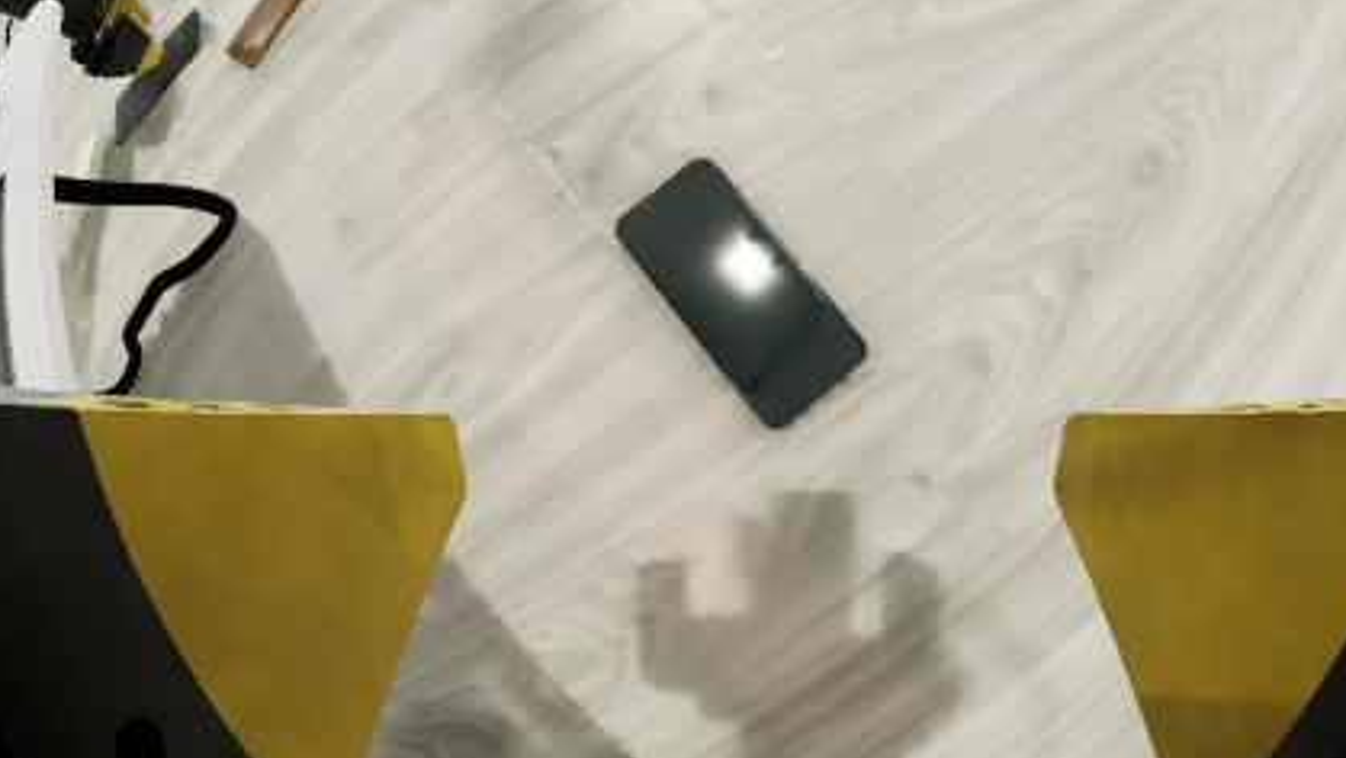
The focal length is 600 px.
How wide is the black phone at pixel x=814, y=342, for grasping purposes? -> approx. 6.9 centimeters
Give me the longest visible dimension of the black phone at pixel x=814, y=342. -> approx. 14.8 centimeters
What's the z-distance of the brown wallet from the camera? -> approx. 35.9 centimeters
